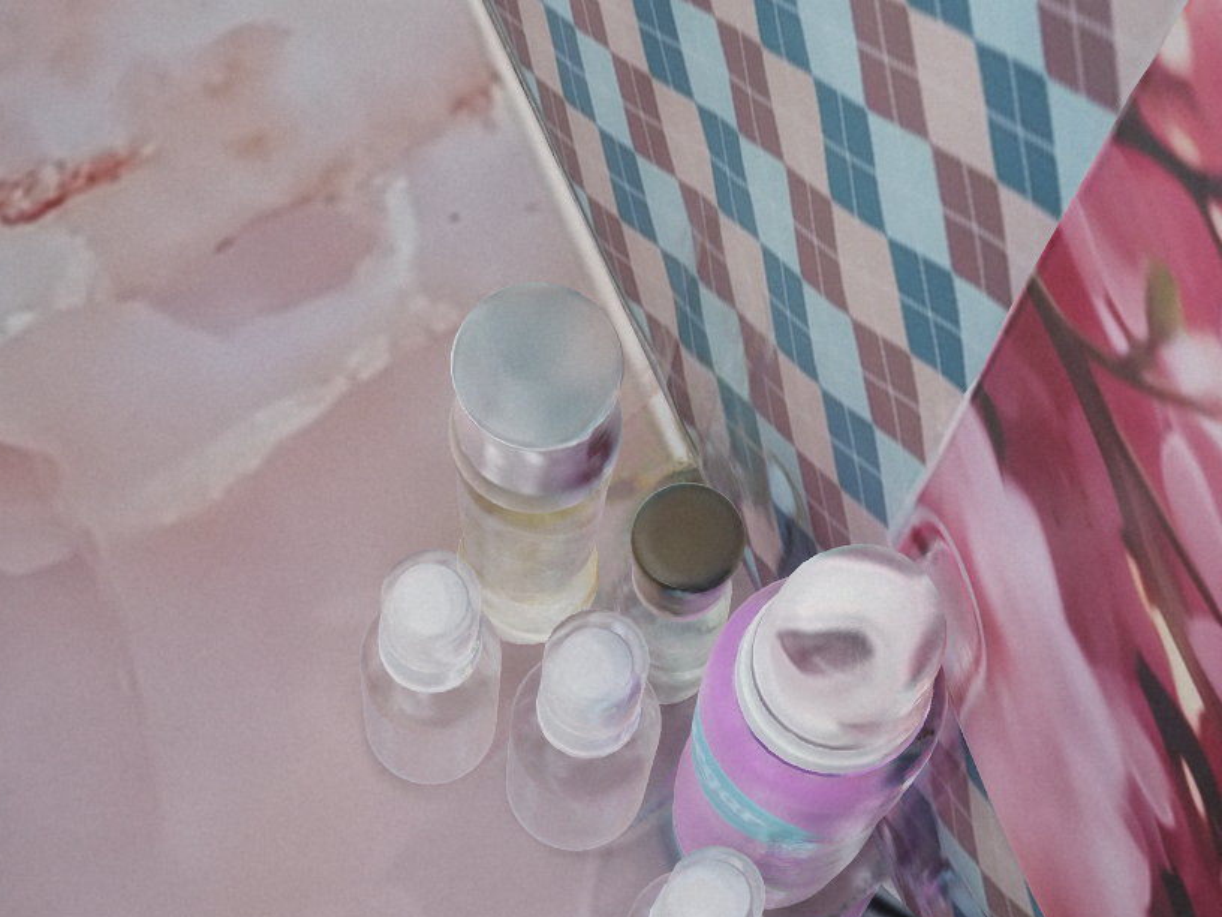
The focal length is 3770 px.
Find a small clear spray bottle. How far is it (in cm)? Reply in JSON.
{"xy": [559, 764], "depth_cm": 75.5}
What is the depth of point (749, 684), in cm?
67.6
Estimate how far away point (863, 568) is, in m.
0.65
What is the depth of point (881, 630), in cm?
64.5
